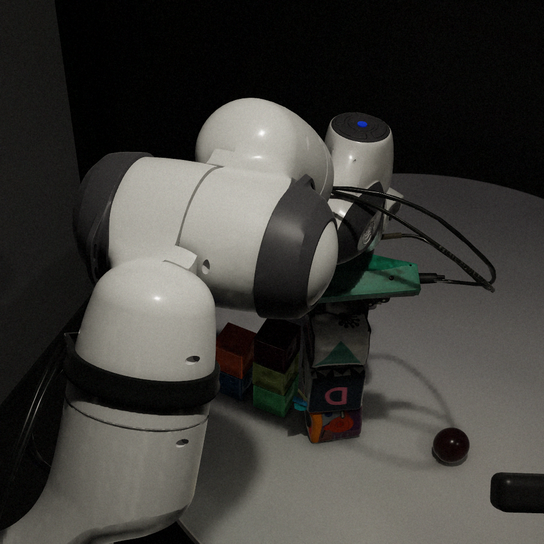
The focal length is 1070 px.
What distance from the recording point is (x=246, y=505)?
1550 millimetres

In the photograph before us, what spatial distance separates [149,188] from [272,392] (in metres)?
0.850

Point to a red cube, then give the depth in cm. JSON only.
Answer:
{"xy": [275, 353], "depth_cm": 157.4}

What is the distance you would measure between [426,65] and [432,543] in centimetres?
101.4

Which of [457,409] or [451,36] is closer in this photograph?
[457,409]

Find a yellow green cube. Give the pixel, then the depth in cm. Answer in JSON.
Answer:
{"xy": [271, 379], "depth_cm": 161.5}

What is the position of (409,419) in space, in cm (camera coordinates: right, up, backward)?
(21.6, -23.2, -166.7)

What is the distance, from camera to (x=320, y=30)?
2194 millimetres

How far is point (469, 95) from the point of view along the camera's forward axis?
213.1cm

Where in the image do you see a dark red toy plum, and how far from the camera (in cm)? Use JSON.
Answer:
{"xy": [454, 443], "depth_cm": 157.7}

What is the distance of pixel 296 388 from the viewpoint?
5.526 ft

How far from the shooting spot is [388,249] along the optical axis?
1945 mm

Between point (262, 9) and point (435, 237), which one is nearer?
point (435, 237)

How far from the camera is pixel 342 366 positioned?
1.531m

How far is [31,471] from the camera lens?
2.452m

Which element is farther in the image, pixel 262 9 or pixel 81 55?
pixel 81 55

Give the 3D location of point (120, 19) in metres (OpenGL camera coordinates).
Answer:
(-0.344, 0.574, -2.427)

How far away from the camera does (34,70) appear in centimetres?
226.2

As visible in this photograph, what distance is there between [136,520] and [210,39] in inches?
67.38

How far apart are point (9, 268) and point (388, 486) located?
3.881 feet
